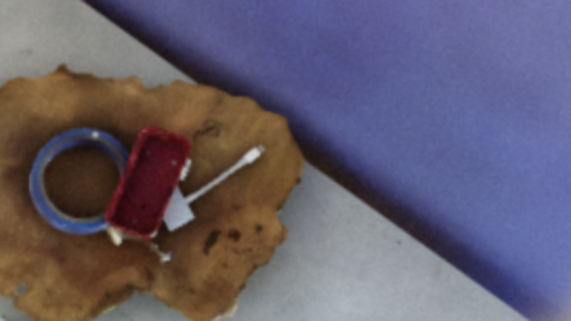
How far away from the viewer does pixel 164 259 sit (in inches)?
42.71

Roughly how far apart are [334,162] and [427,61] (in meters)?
0.322

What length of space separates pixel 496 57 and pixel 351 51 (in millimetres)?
165

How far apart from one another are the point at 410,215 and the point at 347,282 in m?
0.105

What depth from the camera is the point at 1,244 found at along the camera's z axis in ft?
3.660

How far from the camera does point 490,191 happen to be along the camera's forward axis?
3.496ft

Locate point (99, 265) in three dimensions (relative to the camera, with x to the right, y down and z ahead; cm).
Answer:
(-16.8, 9.5, 113.7)

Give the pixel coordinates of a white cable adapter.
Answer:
(175, 208)

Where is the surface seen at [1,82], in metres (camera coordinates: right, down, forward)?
(-0.274, -0.075, 1.205)

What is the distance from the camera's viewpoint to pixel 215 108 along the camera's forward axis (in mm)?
1178

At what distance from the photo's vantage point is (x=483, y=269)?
48.79 inches

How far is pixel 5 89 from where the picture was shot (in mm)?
1159

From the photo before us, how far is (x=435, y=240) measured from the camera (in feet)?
4.108

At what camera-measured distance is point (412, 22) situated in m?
0.891

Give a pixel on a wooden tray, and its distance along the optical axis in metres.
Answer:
[47,267], 1.121 metres
